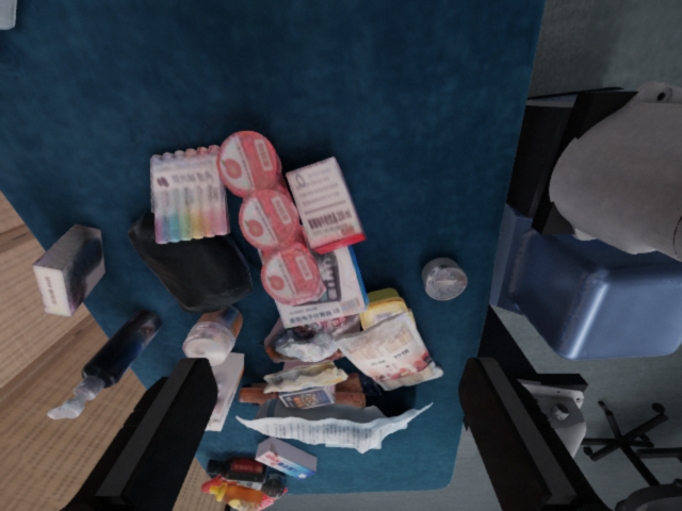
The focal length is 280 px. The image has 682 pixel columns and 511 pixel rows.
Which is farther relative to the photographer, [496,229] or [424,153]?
[496,229]

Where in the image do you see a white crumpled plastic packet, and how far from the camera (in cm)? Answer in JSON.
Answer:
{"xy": [314, 353], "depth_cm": 45.2}

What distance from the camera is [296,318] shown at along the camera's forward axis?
0.394 meters

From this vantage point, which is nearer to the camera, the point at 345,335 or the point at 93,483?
the point at 93,483

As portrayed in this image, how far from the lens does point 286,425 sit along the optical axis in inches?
19.92

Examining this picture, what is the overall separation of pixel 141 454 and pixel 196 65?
1.241ft

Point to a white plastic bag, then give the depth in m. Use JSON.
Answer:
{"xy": [325, 418], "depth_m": 0.513}

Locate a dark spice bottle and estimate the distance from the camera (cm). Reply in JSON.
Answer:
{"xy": [273, 480], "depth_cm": 77.5}

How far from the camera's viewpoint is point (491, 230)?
1.339 feet

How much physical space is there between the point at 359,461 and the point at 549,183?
802mm

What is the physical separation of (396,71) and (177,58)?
246mm

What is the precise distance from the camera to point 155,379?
595 millimetres

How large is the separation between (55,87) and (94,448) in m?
1.311

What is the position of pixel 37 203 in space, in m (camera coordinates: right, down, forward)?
(-0.436, -0.074, 0.398)

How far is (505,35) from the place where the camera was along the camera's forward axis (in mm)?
295

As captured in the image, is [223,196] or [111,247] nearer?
[223,196]

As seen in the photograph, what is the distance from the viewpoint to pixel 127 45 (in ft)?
0.997

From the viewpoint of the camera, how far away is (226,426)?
68.2cm

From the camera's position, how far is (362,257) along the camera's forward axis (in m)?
0.434

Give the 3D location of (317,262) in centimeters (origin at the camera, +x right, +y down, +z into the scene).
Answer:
(-3.2, 0.9, 37.5)

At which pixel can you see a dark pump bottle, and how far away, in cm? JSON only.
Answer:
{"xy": [107, 359], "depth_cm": 40.5}
